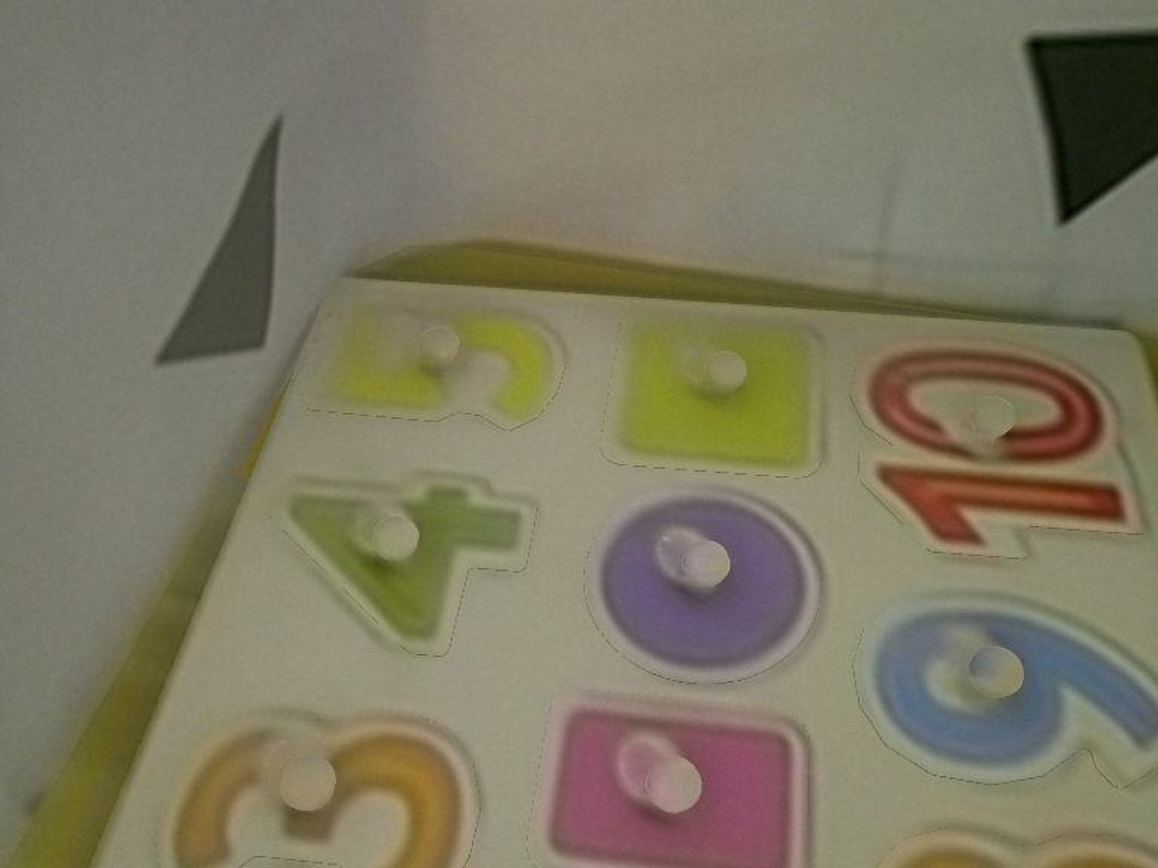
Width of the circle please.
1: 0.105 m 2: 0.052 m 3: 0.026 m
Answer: 2: 0.052 m
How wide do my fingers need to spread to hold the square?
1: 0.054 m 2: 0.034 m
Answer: 1: 0.054 m
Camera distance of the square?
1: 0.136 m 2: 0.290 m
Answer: 2: 0.290 m
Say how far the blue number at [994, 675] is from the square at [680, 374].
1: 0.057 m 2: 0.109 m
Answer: 2: 0.109 m
